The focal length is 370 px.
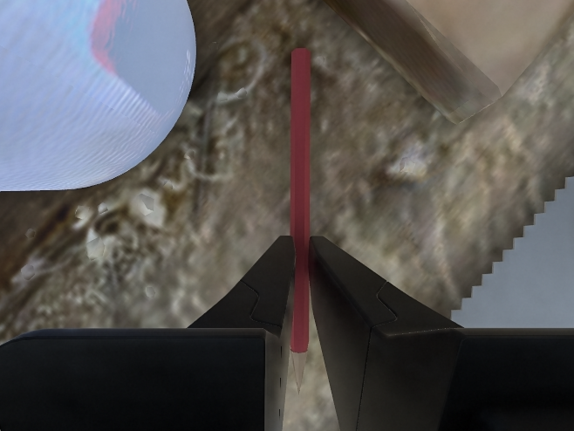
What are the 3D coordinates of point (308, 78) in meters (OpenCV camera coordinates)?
(0.006, -0.043, 0.113)

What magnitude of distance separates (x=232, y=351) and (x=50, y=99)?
5.8 cm

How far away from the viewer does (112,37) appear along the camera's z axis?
7.0 cm

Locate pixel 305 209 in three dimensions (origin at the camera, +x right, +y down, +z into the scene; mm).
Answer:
(5, -2, 112)

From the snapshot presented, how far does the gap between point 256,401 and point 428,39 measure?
9.6cm

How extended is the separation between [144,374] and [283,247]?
6.2cm

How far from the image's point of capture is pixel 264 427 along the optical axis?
4.3cm

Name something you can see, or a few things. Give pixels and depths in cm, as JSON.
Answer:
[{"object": "red pencil", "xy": [297, 338], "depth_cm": 11.2}]

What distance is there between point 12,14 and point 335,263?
7.3 centimetres

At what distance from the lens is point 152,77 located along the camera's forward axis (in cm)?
9.4

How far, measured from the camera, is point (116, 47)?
2.86 inches

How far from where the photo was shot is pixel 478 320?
0.113 metres

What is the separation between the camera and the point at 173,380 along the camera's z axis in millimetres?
39

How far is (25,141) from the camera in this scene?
71 millimetres

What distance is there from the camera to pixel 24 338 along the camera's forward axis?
36mm
